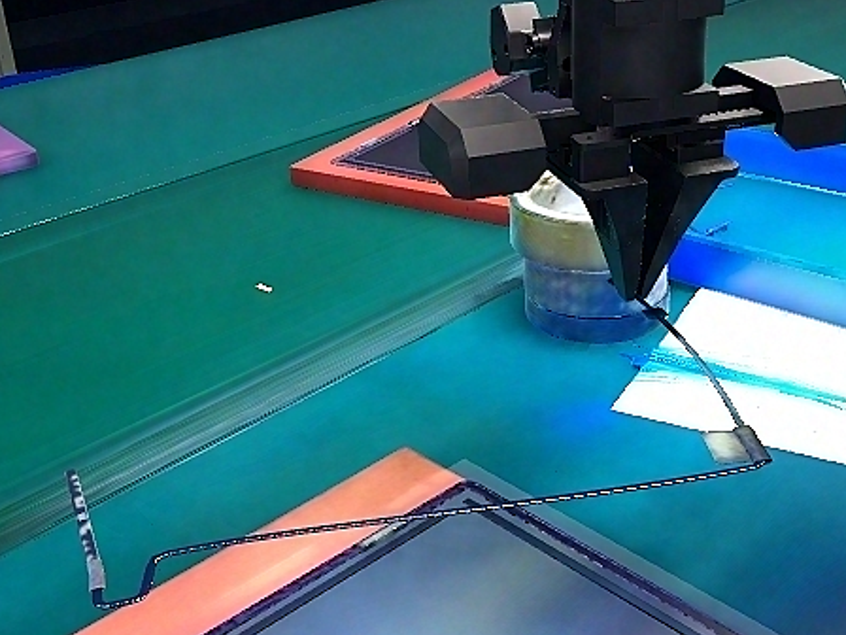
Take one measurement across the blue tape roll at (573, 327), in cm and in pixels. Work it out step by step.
Actual size ≈ 8.4 cm
Edge pixels: (526, 313), (649, 333)
Apparent size = √((649 - 526)² + (333 - 313)²) = 125 px
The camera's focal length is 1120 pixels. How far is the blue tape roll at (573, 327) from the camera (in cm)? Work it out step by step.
Distance from the camera = focal length · actual size / apparent size = 1120 · 8.4 / 125 = 75.3 cm
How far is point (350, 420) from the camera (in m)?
0.67
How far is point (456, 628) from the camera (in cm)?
47.7
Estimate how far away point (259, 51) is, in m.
1.53
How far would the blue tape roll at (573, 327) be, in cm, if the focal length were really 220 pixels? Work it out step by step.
Distance from the camera = focal length · actual size / apparent size = 220 · 8.4 / 125 = 14.8 cm
